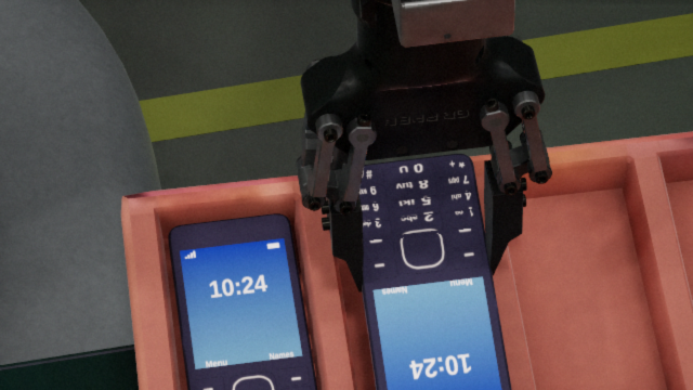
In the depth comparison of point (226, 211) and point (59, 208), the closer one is point (226, 211).
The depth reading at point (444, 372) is 104 cm.
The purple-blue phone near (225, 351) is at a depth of 109 cm.
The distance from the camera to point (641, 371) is 110 cm.
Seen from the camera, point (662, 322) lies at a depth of 110 cm.
